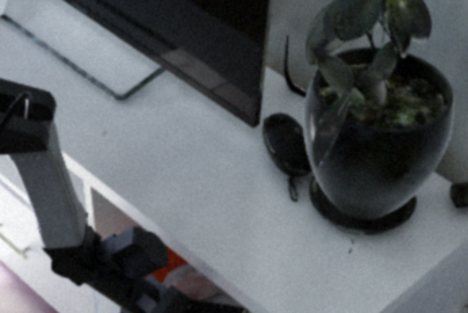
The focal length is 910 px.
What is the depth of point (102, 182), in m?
1.505
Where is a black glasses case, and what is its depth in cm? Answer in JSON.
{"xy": [279, 141], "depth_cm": 154.8}
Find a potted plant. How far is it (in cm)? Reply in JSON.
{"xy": [359, 163], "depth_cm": 132.8}
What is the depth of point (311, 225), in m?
1.485
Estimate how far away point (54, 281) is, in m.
1.872
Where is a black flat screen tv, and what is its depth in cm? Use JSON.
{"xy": [223, 23], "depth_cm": 150.2}
